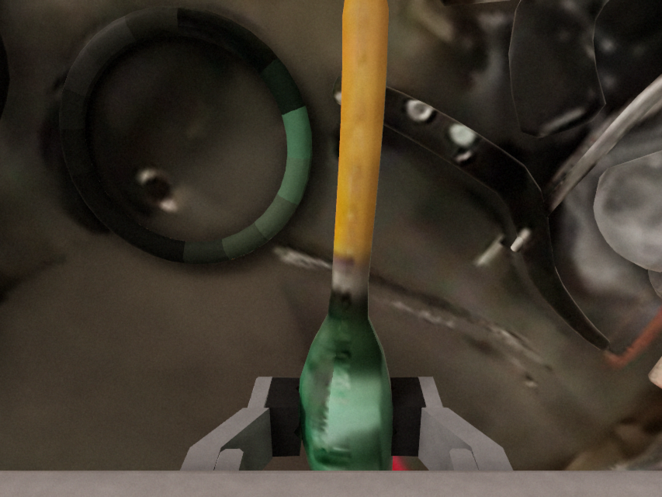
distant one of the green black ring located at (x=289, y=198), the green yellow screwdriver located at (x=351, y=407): the green black ring
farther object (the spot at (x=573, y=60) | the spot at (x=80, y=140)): the spot at (x=80, y=140)
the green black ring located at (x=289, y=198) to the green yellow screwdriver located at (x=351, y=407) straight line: 9.1 cm
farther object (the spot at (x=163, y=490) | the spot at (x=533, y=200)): the spot at (x=533, y=200)
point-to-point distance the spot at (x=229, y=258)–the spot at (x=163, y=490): 11.2 cm
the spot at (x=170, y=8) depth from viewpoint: 16.1 cm
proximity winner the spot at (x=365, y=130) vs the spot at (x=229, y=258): the spot at (x=365, y=130)
